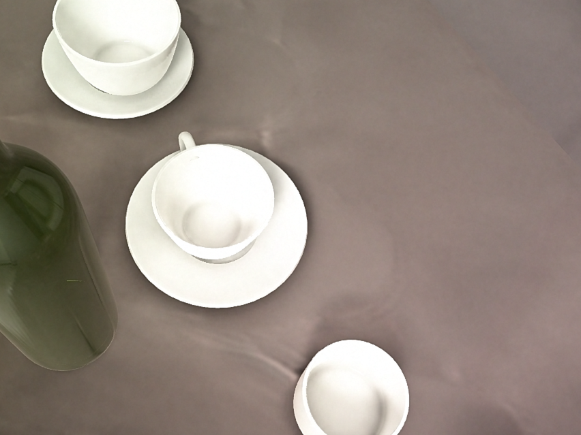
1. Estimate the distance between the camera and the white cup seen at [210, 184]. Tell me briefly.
50.0 centimetres from the camera.
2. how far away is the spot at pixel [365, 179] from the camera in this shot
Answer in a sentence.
It's 55.2 centimetres away.
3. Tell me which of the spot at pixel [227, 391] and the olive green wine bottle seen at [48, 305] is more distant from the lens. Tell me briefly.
the spot at pixel [227, 391]
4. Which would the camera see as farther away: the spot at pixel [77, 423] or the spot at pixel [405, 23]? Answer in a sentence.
The spot at pixel [405, 23] is the farther one.
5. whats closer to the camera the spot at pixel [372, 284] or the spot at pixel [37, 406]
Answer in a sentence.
The spot at pixel [37, 406] is closer.
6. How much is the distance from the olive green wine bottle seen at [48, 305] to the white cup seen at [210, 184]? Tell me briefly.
Just about 20.5 centimetres.
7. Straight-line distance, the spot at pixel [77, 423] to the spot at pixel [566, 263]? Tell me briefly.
Approximately 42.0 centimetres.
